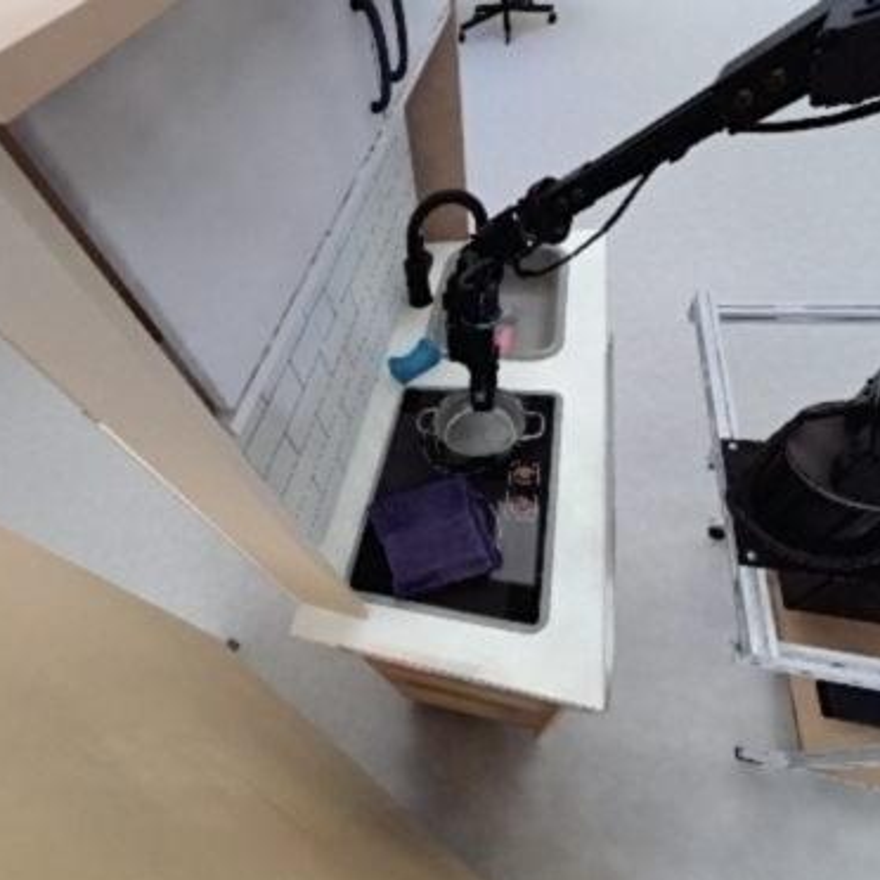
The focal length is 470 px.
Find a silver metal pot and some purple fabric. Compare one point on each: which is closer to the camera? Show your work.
Silver metal pot: pixel (455, 431), depth ≈ 54.9 cm
Purple fabric: pixel (455, 538), depth ≈ 46.3 cm
Compare the depths: 46.3 < 54.9
Closer: purple fabric
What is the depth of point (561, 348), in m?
0.60
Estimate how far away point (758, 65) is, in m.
0.23
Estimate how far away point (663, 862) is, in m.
0.81
